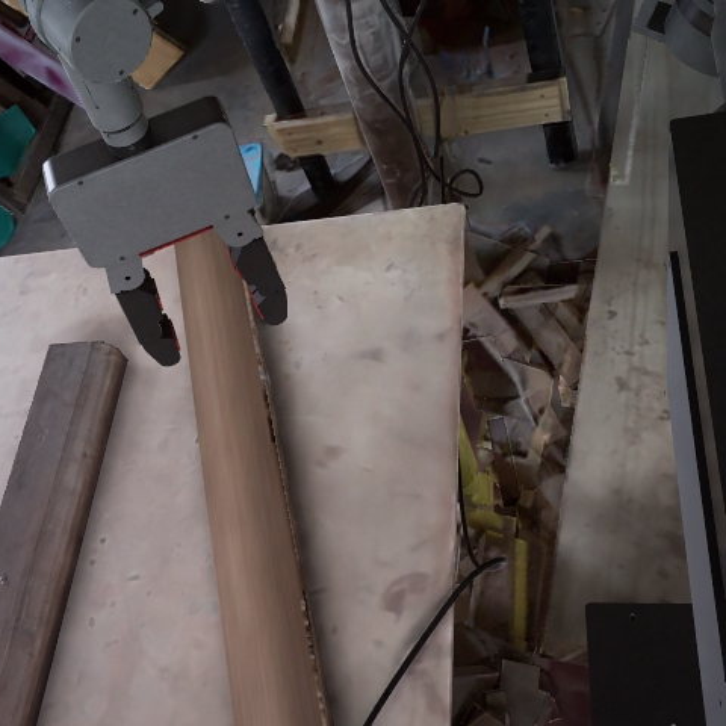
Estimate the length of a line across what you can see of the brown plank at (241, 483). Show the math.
Physical size ≈ 9.9 cm
Endpoints: (204, 490), (287, 475)
Size in pixels = √((287 − 204)² + (490 − 475)²) = 84 px
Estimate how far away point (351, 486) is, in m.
1.091
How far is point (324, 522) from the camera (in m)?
1.078
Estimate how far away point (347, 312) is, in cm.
122.7
